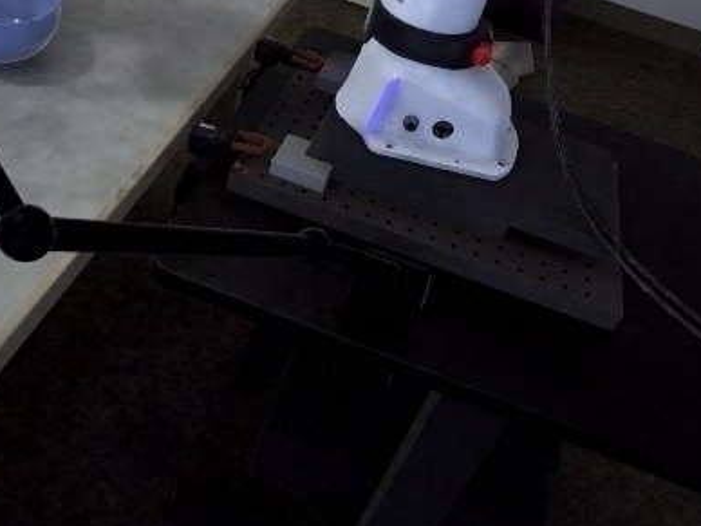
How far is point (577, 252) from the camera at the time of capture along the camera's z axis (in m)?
0.888

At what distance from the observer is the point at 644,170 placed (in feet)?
3.620

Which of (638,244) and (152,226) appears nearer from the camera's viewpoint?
(152,226)

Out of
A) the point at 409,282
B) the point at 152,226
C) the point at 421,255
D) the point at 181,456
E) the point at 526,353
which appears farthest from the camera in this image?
the point at 181,456

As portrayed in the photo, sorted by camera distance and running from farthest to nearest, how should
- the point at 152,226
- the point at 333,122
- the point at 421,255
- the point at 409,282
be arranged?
the point at 333,122, the point at 421,255, the point at 409,282, the point at 152,226

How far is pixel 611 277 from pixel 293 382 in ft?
2.003

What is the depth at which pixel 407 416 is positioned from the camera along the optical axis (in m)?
1.317

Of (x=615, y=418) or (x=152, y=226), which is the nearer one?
(x=152, y=226)

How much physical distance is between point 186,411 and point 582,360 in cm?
89.7

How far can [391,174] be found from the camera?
2.767 ft

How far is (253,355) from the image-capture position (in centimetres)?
152.8

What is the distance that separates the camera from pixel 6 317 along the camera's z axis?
0.628m

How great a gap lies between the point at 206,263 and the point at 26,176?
0.206 meters

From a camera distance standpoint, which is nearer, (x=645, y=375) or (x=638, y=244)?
(x=645, y=375)

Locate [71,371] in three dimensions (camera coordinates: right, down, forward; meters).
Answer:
(-0.550, 0.214, 1.473)

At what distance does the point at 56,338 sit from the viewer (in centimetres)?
151.6

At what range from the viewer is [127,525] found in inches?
51.16

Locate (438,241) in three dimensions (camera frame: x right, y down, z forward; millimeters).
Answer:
(95, -24, 839)

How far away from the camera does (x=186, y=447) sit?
1429 mm

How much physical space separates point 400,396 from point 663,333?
56.3cm

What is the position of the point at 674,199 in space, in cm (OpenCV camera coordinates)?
(44.0, -8.8, 106.8)

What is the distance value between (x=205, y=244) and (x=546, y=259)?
44.2 centimetres

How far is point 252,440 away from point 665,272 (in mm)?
845
